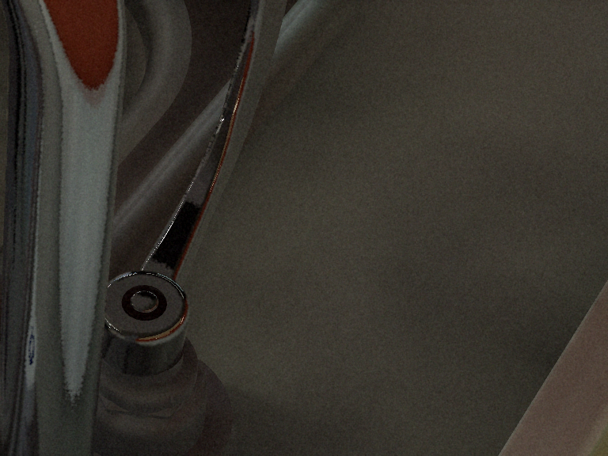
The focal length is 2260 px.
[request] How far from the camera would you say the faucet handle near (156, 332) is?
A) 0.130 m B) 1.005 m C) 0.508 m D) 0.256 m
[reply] C)
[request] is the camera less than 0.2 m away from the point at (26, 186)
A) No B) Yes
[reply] A)
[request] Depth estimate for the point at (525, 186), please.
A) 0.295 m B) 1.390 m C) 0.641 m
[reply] C)
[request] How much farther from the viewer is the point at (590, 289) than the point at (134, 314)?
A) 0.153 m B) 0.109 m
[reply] B)
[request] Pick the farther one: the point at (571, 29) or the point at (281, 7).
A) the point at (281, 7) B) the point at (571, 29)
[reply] B)
